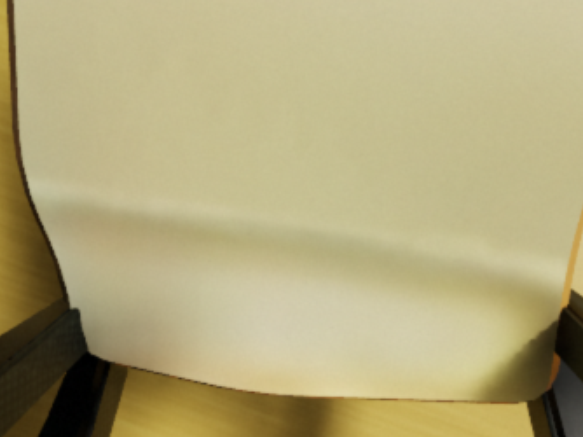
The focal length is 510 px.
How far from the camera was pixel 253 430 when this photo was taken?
6.99 inches

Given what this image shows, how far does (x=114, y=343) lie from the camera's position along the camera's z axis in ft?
0.314

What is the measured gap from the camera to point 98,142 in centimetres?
8.4

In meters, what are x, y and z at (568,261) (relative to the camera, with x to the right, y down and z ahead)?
(0.048, 0.007, 0.084)

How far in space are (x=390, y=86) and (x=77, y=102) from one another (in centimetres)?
4.9

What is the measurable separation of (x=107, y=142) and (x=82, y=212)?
13mm

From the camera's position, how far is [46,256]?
18.8 centimetres

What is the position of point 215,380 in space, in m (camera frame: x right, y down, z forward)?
(-0.014, 0.030, 0.097)

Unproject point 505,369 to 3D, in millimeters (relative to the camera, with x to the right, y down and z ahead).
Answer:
(40, 28, 92)

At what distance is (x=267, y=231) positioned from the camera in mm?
87

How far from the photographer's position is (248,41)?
77 millimetres

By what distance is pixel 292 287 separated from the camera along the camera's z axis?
0.090 meters

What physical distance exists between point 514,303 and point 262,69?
5.8 centimetres

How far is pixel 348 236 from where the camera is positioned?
0.086 metres

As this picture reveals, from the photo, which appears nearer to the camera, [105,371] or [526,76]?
[526,76]

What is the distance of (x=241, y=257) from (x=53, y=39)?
44 millimetres

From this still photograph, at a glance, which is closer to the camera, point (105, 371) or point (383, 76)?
point (383, 76)

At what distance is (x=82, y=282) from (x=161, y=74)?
0.128ft

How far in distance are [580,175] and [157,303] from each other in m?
0.075

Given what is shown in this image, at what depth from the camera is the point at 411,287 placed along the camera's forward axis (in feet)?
0.288
